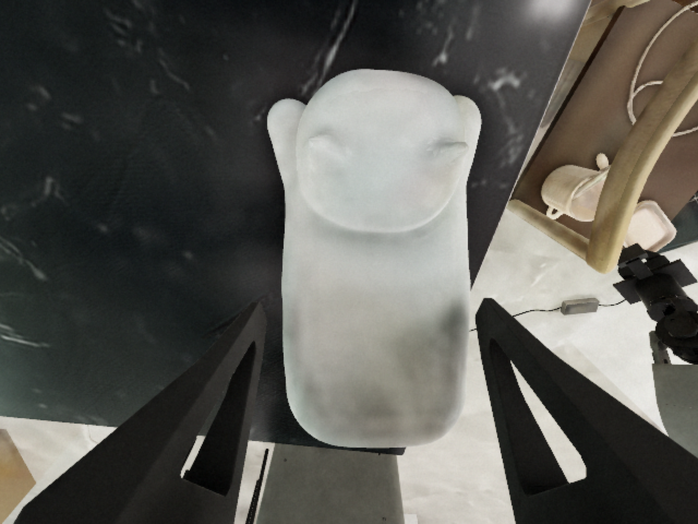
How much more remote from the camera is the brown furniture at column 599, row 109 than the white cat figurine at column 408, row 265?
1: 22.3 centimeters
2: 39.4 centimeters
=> 2
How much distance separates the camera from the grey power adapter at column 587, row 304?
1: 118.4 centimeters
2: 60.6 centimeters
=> 1
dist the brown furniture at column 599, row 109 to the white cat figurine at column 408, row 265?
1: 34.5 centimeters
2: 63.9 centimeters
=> 2
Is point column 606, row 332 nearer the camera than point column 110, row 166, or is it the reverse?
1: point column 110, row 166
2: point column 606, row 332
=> 1
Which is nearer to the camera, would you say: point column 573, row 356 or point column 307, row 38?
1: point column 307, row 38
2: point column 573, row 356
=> 1
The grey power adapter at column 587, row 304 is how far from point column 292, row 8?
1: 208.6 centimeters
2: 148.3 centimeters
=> 2
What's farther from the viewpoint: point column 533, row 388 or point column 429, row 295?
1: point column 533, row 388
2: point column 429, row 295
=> 2
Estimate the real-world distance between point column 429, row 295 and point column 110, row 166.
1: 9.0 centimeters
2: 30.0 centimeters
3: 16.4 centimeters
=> 3
